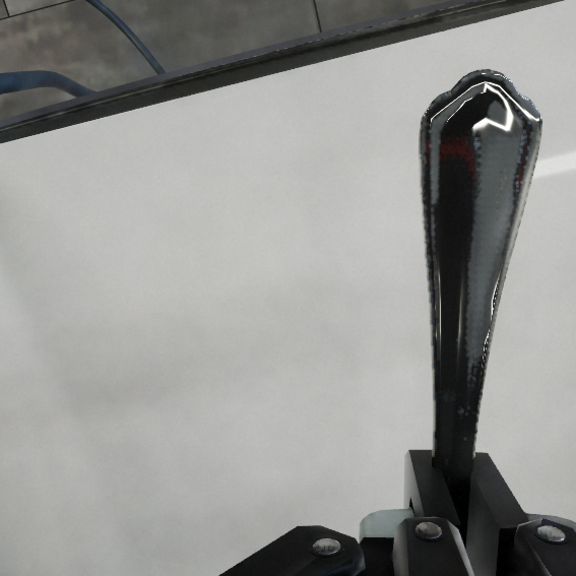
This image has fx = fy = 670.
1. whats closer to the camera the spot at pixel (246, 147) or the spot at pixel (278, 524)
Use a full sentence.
Comparing how far the spot at pixel (246, 147) and the spot at pixel (278, 524) are from the camera, the nearer is the spot at pixel (246, 147).
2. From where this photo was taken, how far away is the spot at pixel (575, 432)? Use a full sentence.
The photo places the spot at pixel (575, 432) at a depth of 24.6 centimeters.
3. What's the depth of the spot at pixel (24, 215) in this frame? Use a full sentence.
The scene depth at the spot at pixel (24, 215) is 24.1 centimeters.
